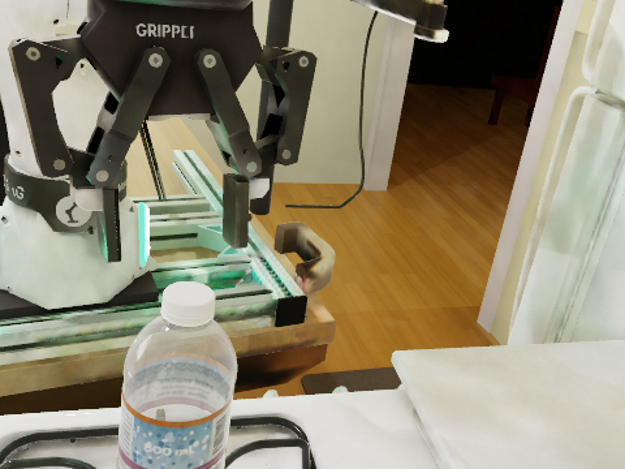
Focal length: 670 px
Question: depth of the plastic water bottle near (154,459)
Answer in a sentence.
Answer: The camera is 0.372 m from the plastic water bottle near (154,459).

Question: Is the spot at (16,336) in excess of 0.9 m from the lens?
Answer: no

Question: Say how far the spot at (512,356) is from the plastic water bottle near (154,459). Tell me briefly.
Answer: ~0.403 m

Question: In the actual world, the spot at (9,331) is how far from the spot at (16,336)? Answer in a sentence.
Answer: I'd say 0.008 m.

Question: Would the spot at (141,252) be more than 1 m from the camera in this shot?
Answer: no

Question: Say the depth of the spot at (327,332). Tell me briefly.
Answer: About 0.840 m.

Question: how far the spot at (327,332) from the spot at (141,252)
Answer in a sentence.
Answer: They're about 0.247 m apart.

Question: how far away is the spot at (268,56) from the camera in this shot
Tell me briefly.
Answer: 0.334 m.

